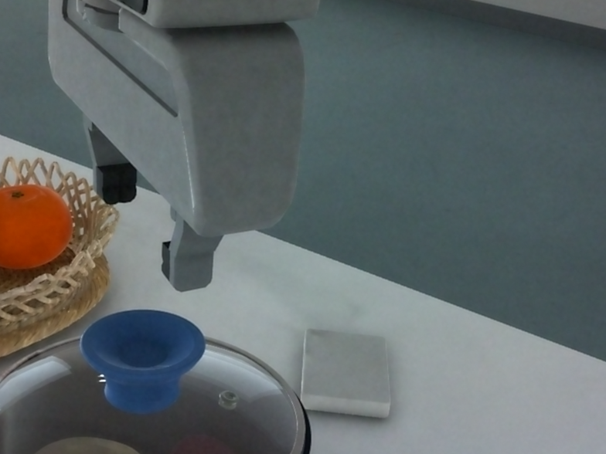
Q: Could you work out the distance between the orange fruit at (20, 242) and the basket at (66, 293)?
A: 0.062 m
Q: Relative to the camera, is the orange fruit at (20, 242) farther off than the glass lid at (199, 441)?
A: Yes
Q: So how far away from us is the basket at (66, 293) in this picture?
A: 0.747 m
